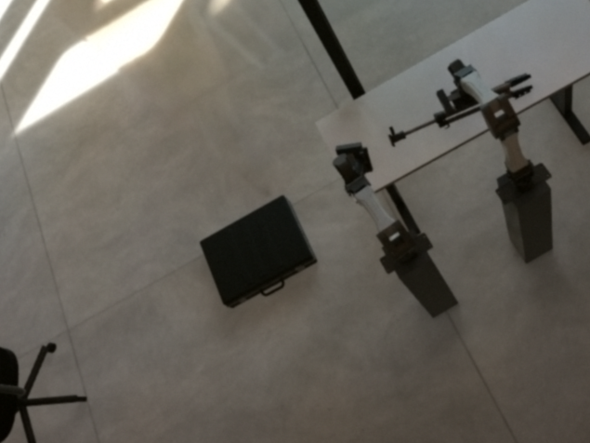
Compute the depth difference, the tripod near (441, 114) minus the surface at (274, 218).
-1.00 m.

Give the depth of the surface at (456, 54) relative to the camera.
2.93 m.

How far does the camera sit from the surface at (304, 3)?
2.56 m.

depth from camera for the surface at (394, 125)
2.92 m.

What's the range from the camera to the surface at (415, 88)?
2.94 m.

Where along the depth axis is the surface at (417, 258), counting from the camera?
2.65 m.

